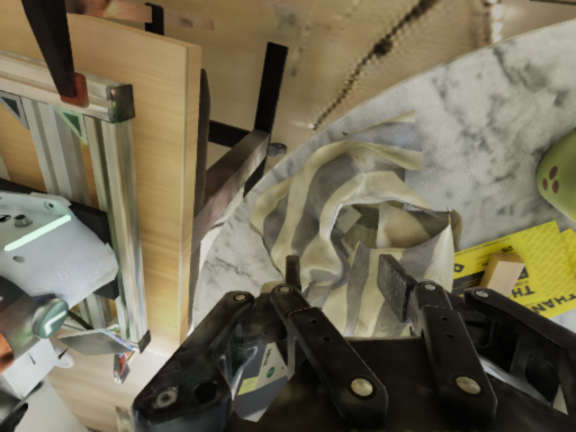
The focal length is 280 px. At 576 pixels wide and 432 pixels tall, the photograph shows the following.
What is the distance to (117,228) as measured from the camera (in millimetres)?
393

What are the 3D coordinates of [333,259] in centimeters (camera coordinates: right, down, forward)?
(3.7, 3.5, 22.9)

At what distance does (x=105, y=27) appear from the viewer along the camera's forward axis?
29.4 cm

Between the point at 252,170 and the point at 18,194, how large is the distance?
521mm

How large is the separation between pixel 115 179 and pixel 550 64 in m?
0.45

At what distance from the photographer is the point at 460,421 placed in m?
0.06

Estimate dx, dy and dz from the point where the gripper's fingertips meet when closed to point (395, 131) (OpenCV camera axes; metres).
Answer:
(0.057, -0.100, 0.057)

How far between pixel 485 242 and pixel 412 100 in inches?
6.86

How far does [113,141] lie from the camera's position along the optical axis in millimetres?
321

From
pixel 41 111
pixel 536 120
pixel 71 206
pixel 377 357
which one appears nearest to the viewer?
pixel 377 357

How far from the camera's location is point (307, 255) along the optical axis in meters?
0.24

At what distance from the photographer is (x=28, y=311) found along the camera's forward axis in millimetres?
310

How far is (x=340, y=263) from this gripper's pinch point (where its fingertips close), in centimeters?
6.2

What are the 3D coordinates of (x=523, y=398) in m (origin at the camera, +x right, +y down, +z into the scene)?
(0.061, 0.047, 0.072)

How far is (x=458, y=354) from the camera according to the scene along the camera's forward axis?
0.08 metres

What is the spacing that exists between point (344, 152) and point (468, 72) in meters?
0.13

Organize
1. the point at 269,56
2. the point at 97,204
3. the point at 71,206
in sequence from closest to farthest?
the point at 71,206 < the point at 97,204 < the point at 269,56

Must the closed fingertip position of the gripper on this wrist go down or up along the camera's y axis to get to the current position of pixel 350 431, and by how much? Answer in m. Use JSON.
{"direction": "down", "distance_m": 0.017}

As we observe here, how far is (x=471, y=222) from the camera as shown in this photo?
292 mm

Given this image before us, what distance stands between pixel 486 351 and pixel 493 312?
0.068 ft

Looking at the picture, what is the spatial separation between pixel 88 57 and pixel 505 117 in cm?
42.6

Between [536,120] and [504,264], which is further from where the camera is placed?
[504,264]

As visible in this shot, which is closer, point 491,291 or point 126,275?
point 491,291

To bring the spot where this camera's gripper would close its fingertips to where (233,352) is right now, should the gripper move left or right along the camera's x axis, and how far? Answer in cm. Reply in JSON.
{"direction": "left", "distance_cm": 5.2}

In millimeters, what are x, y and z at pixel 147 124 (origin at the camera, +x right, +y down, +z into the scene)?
(-171, -112, 341)

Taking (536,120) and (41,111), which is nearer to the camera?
(536,120)

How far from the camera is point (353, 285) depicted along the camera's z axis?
0.24 metres
